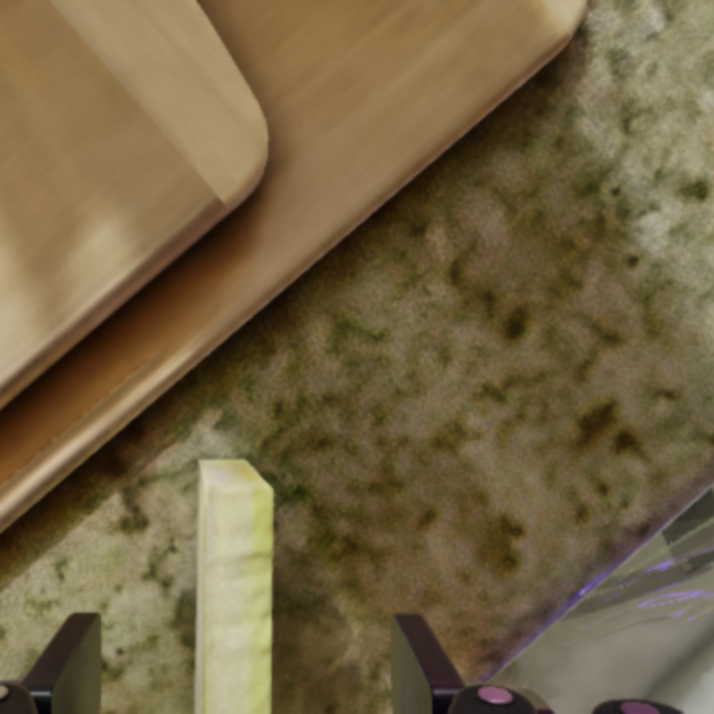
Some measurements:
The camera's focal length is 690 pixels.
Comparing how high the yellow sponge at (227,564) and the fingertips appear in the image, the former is higher.
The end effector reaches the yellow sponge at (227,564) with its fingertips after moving 0.6 cm left, 1.0 cm up and 3.3 cm forward.
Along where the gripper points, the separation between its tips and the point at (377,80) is 8.1 cm.
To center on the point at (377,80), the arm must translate right.
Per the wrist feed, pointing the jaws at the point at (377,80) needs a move up.
